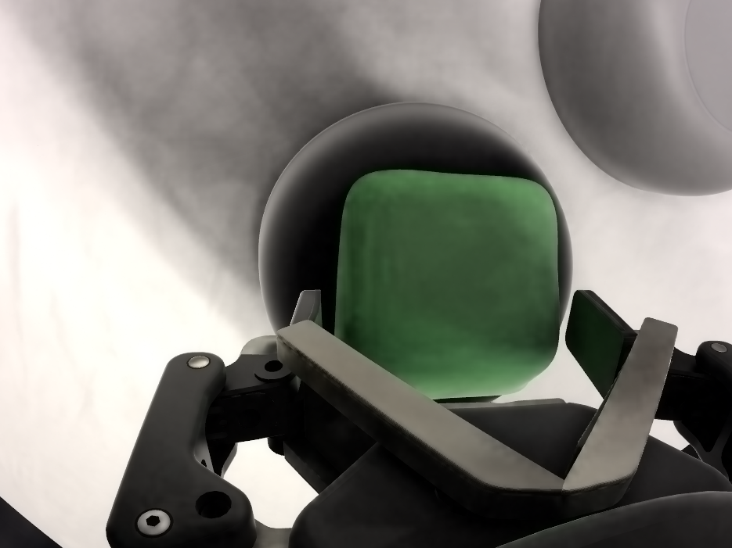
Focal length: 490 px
Q1. How far is the green rounded square block at [452, 249] from me, looking through this camera (mm)? Answer in JSON.
A1. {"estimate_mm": 159}

Q2. Checking: how far is point [414, 112] from my camera right now (mm)? Answer in JSON.
A2. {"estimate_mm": 216}

Q3. Point [497, 435] — depth (mm)? Answer in JSON.
A3. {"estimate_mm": 89}

Q4. Give me the range from the camera to point [713, 485]. Answer in mm. Answer in JSON.
A4. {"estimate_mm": 68}

Q5. Okay, point [635, 112] versus point [646, 301]: which one's closer to the camera? Answer in JSON.
A5. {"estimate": "point [635, 112]"}

